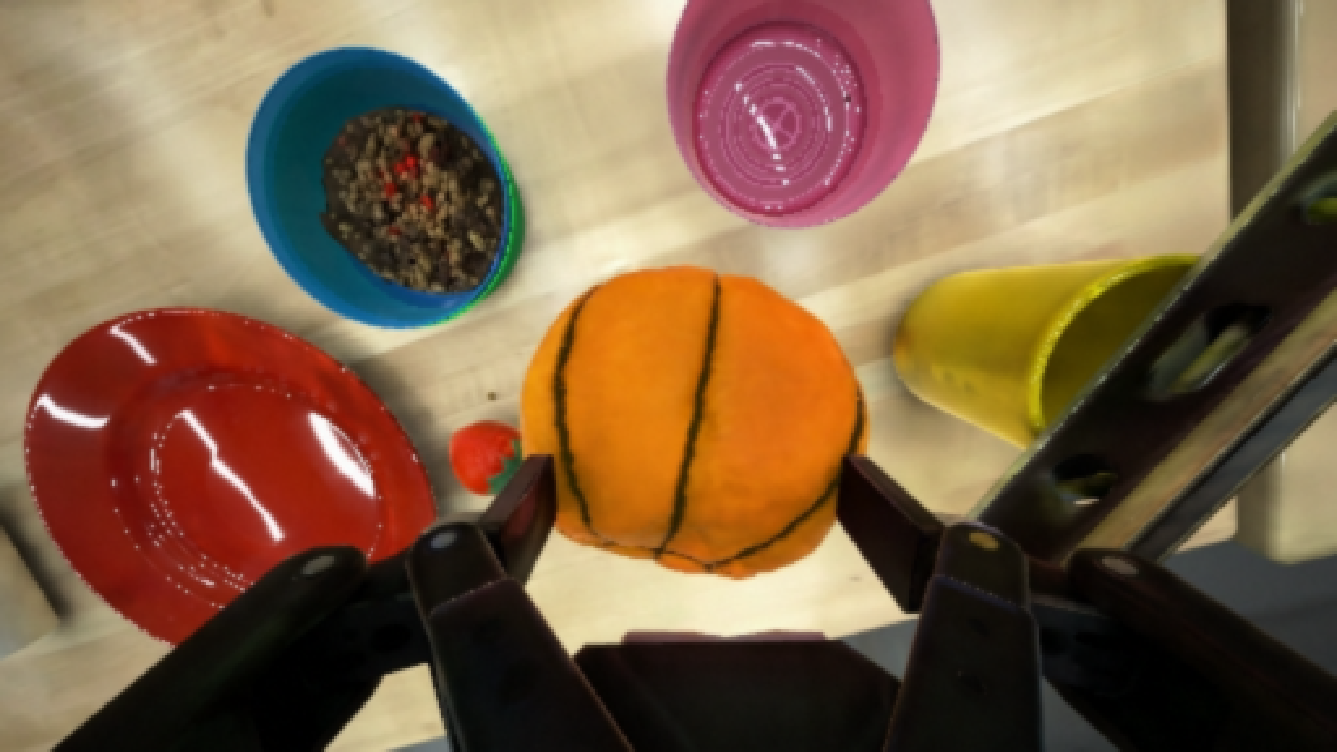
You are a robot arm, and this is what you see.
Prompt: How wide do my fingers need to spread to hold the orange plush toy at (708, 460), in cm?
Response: 10.4

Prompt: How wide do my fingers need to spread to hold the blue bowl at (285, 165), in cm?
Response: 11.8

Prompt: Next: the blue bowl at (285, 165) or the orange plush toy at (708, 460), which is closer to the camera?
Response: orange plush toy

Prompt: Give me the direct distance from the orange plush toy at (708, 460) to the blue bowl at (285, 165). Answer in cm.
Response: 24.6

